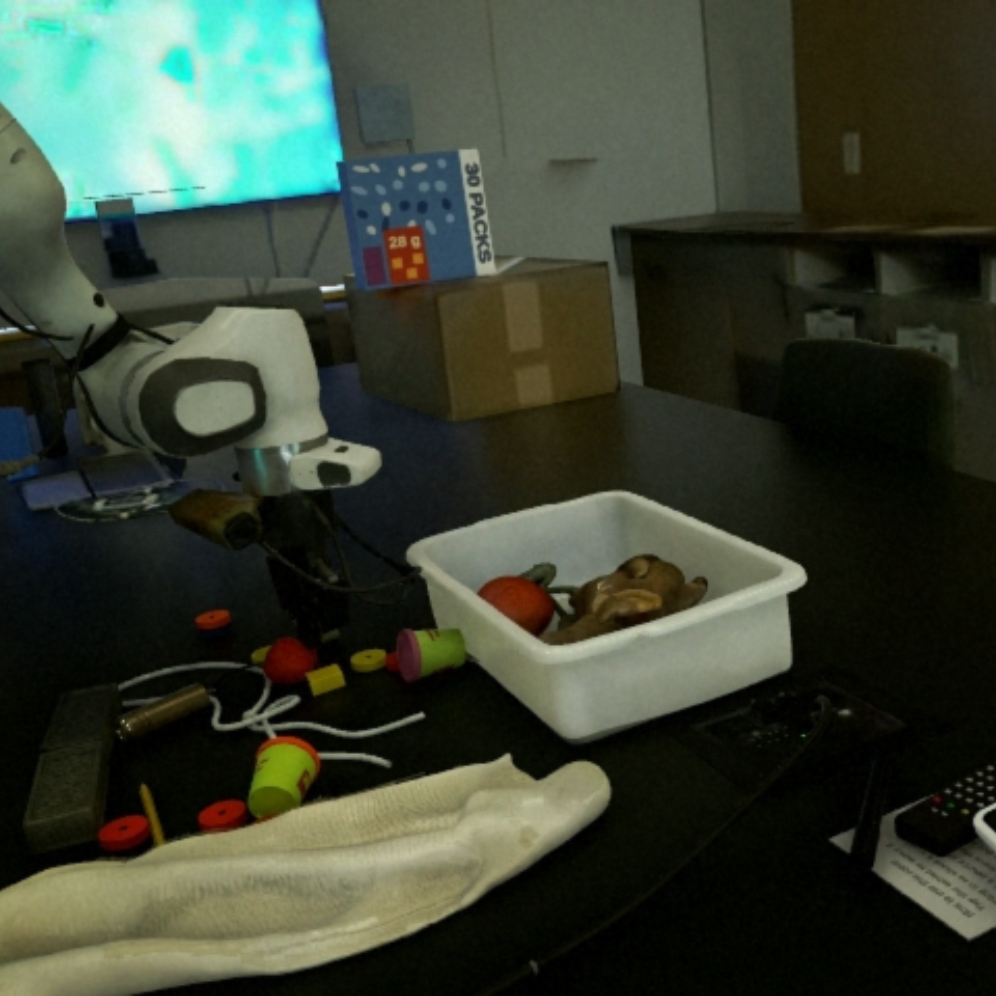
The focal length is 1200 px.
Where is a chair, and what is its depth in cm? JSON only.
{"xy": [874, 397], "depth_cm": 183.2}
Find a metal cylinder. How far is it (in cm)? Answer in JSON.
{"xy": [129, 729], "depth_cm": 106.1}
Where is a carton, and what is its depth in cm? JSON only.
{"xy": [538, 310], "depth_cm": 233.8}
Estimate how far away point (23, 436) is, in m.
2.147
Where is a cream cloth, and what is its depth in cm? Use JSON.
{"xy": [241, 909], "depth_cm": 76.8}
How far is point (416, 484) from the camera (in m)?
1.871
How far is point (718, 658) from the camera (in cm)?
103.4
